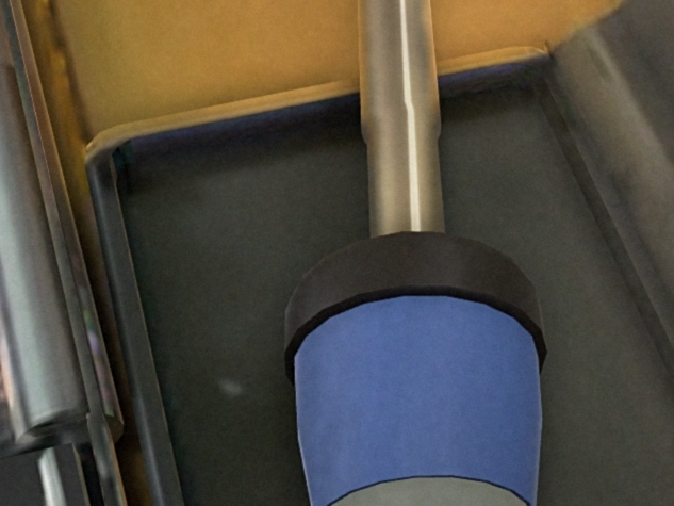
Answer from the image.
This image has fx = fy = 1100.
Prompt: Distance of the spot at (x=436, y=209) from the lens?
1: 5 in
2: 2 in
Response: 1

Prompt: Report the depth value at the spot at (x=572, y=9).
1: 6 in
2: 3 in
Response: 1

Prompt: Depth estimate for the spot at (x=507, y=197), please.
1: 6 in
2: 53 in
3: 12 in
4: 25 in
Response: 1

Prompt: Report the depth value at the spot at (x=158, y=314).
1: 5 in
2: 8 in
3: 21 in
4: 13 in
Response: 1

